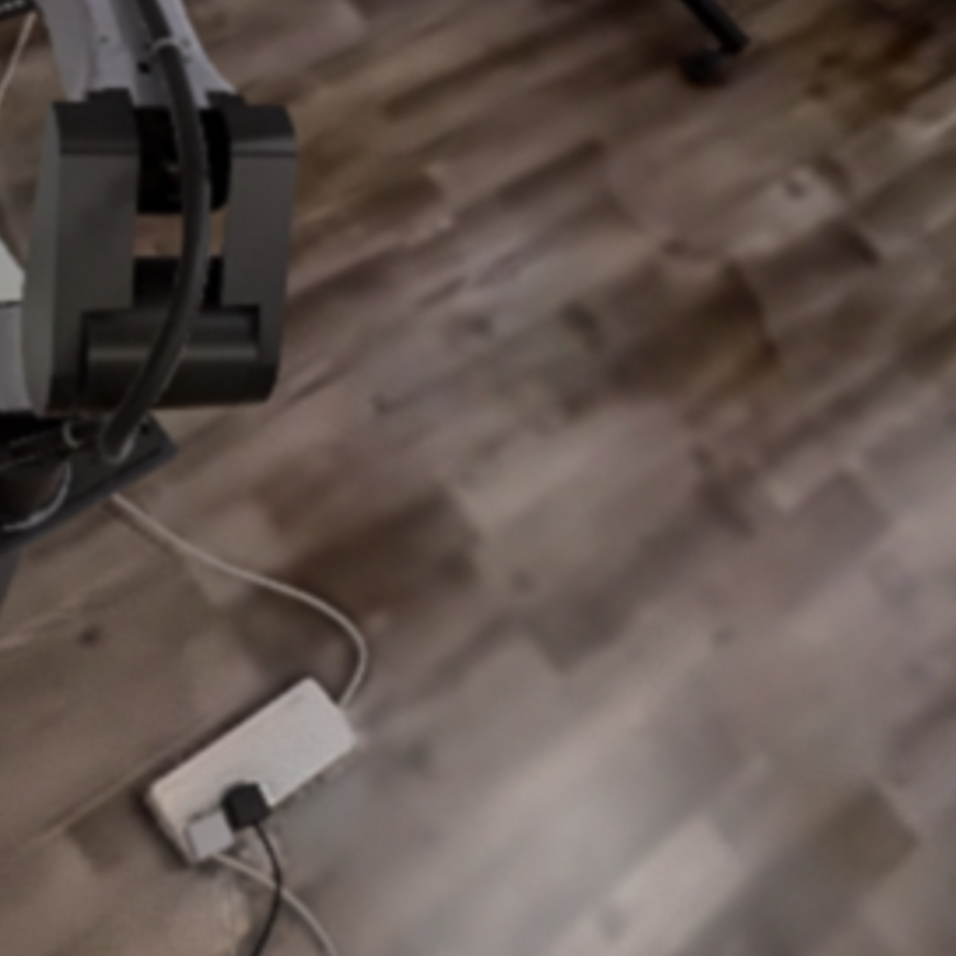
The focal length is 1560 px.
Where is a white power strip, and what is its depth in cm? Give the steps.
Pixel: (292, 726)
Opposite edges: (166, 833), (339, 712)
Span in pixels = sqrt((339 - 166)**2 + (833 - 712)**2) = 211 px
Real span ~ 22.8 cm
Depth = focal length * real span / span in pixels = 1560 * 22.8 / 211 = 168.6 cm
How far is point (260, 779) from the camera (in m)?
1.64
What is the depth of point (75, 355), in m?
0.58
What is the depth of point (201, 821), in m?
1.58
